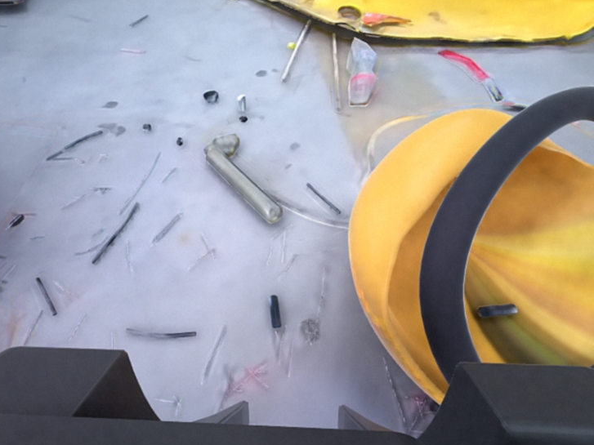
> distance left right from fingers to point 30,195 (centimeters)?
28.6 cm left
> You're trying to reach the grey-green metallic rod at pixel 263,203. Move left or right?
left
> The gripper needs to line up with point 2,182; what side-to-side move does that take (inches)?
12.8 in left
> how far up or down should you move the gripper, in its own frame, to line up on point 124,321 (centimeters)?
4.6 cm down
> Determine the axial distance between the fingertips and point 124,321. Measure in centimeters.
11.3 cm
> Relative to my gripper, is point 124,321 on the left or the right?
left
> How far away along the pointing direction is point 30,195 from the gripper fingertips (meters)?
0.212 m
